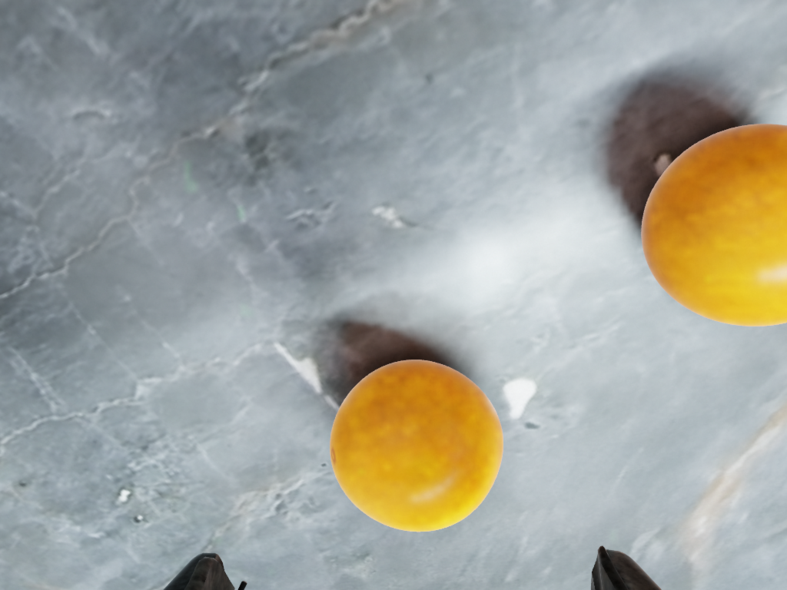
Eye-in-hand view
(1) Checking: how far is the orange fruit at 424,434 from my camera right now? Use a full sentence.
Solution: Measured from the camera, the orange fruit at 424,434 is 115 millimeters away.
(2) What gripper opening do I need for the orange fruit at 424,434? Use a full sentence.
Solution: For the orange fruit at 424,434, the width is 32 millimeters.
